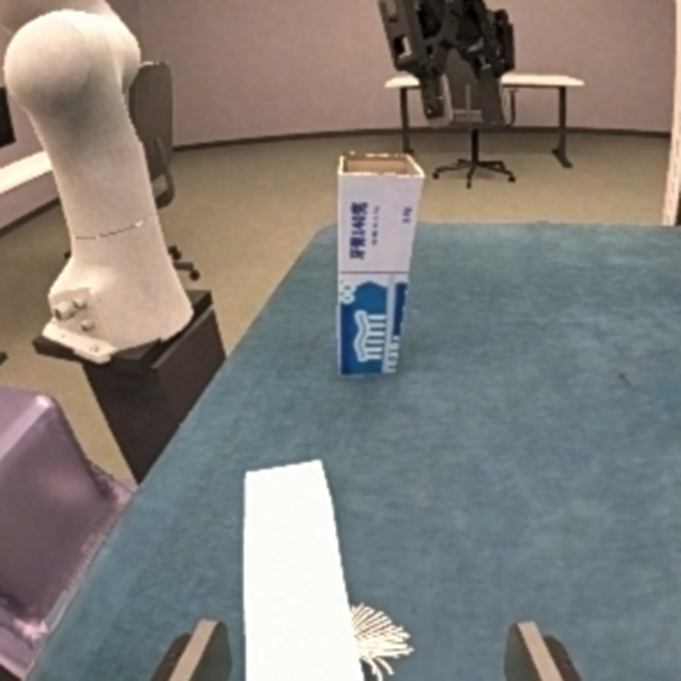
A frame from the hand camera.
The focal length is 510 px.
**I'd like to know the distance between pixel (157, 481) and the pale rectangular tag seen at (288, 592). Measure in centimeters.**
16.3 centimetres

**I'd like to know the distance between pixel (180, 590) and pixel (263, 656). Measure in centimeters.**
8.2 centimetres

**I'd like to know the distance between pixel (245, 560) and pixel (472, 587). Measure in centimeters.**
15.8 centimetres

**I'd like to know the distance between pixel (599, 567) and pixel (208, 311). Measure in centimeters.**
55.2 centimetres

